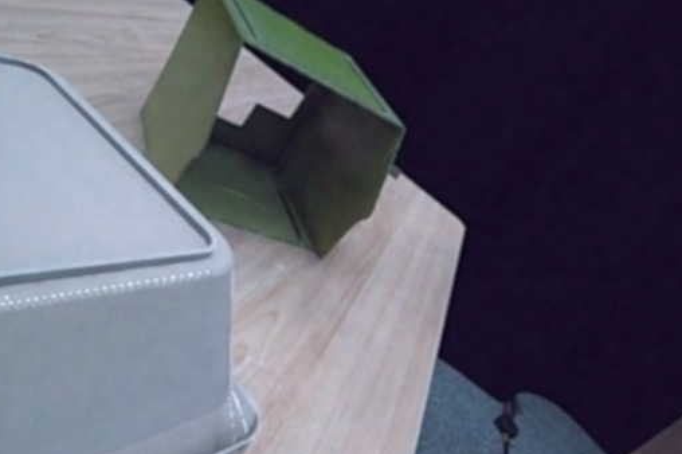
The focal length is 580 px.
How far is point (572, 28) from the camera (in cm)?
142.2
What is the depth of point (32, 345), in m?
0.121
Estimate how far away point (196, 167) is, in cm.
46.7
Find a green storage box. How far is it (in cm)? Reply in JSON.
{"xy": [259, 160], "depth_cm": 55.1}
